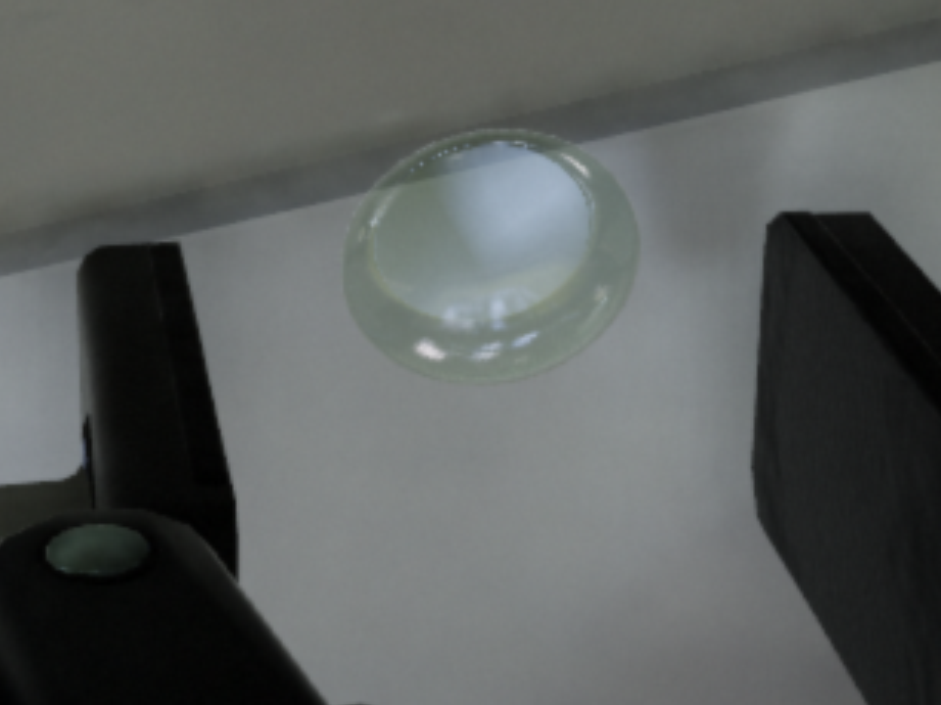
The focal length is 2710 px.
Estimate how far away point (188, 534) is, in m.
0.126
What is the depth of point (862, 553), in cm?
15.3
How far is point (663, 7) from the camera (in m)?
0.178
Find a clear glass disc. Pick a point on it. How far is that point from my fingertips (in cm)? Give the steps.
Where the fingertips would meet: pixel (465, 372), depth ≈ 17.2 cm
Clear glass disc: pixel (525, 234), depth ≈ 16.9 cm
Forward = object depth − fingertip depth = 16.9 − 17.2 = -0.3 cm
Right of the fingertips ≈ 0.3 cm
Down from the fingertips ≈ -0.9 cm
Straight-line distance = √(forward² + right² + down²) = √((-0.3)² + 0.3² + (-0.9)²) = 1.0 cm
